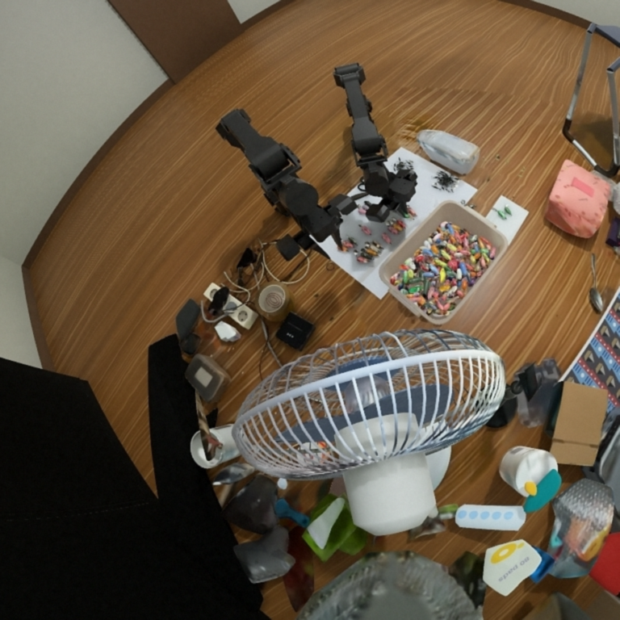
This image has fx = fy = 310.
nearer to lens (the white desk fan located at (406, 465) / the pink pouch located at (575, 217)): The white desk fan.
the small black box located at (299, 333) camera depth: 0.83 metres.
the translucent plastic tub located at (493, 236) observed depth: 0.69 metres.
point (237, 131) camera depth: 0.56 metres.
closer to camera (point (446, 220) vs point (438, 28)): Point (446, 220).
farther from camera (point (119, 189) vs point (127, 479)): Point (119, 189).
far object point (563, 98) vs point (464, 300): Point (563, 98).
